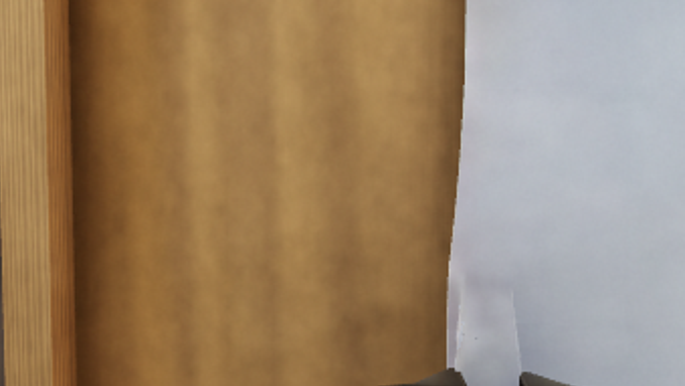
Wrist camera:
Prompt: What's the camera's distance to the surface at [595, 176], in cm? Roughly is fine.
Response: Approx. 24 cm.

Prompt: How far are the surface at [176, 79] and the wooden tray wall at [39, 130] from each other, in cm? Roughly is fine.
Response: Approx. 3 cm.

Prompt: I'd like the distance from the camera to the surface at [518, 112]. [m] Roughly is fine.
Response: Approx. 0.24 m.

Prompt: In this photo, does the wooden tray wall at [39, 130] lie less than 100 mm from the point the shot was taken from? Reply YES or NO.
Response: NO.

